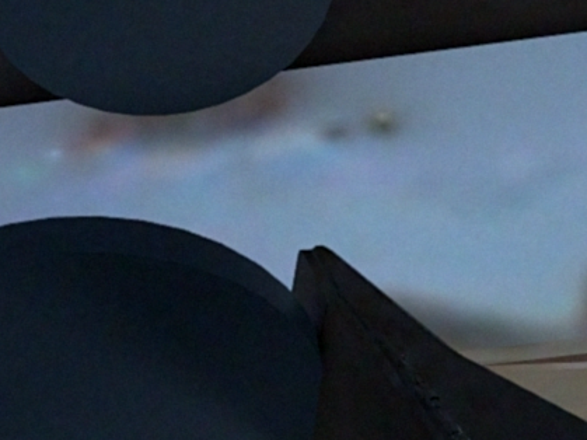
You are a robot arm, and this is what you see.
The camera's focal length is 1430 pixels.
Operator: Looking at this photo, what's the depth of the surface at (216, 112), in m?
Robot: About 0.223 metres.
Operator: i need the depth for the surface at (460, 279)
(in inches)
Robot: About 7.8 inches.
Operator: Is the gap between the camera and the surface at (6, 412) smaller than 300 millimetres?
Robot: Yep.
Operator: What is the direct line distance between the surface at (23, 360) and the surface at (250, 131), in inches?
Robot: About 3.9 inches.
